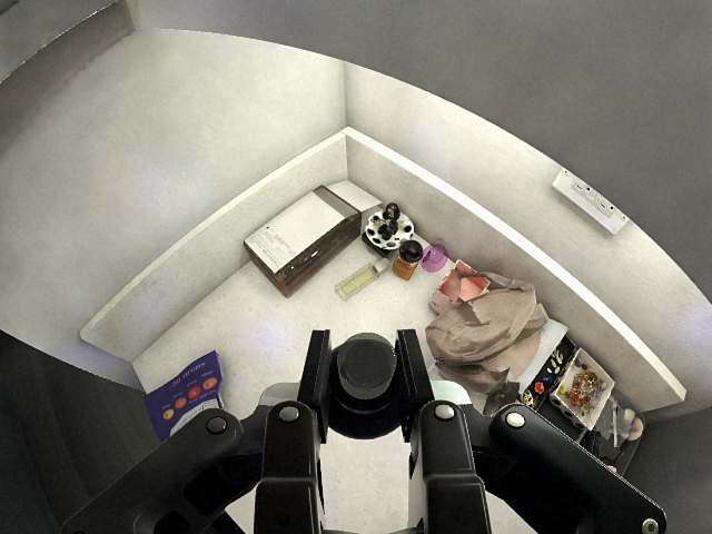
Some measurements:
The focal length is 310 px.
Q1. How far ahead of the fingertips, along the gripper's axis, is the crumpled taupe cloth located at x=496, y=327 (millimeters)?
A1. Around 209 millimeters

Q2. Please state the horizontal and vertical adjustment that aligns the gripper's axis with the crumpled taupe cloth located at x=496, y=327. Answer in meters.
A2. 0.18 meters right and 0.14 meters down

